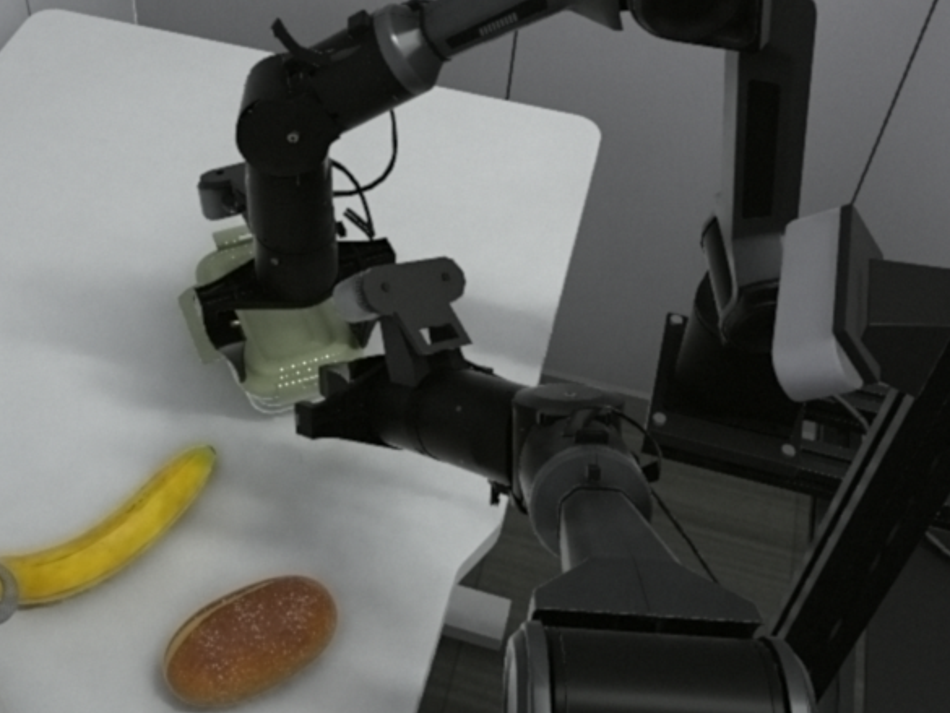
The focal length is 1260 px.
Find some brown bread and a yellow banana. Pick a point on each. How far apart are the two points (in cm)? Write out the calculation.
Brown bread: pixel (275, 629), depth ~ 79.6 cm
Yellow banana: pixel (132, 538), depth ~ 86.3 cm
Difference in the image plane ~ 11.0 cm
Depth difference = 86.3 - 79.6 = 6.7 cm
Straight-line distance = sqrt(difference in the image plane**2 + depth difference**2) = sqrt(11.0**2 + 6.7**2) = 12.9 cm
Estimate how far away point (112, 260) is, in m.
1.088
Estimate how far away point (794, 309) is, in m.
0.469
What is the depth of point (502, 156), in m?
1.187
